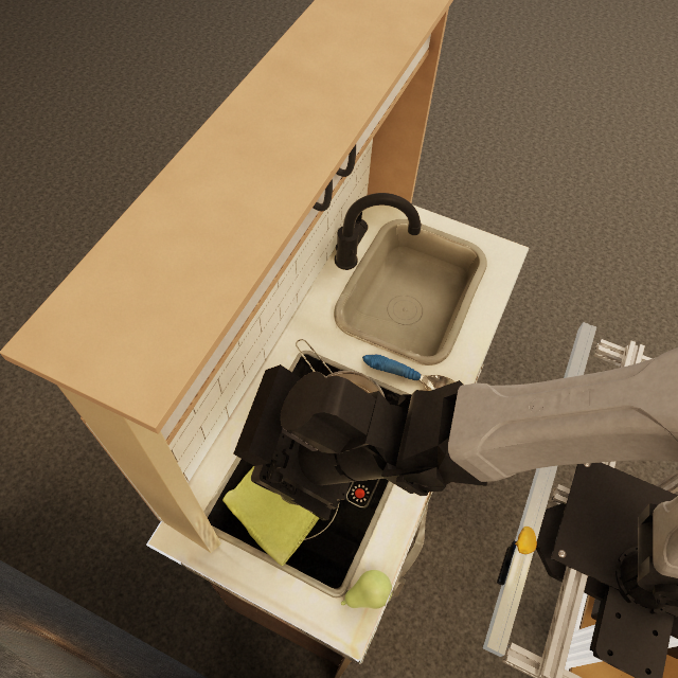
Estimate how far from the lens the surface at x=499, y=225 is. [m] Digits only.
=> 1.911
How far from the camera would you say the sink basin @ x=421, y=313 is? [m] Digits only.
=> 0.986
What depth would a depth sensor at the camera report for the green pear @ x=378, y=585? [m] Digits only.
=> 0.672
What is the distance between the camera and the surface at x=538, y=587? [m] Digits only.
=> 1.363
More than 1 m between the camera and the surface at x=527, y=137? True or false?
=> True
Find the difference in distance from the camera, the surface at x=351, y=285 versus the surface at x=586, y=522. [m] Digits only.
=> 0.202
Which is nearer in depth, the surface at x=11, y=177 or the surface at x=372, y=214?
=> surface at x=372, y=214
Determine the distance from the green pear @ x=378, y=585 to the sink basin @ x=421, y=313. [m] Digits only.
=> 0.448
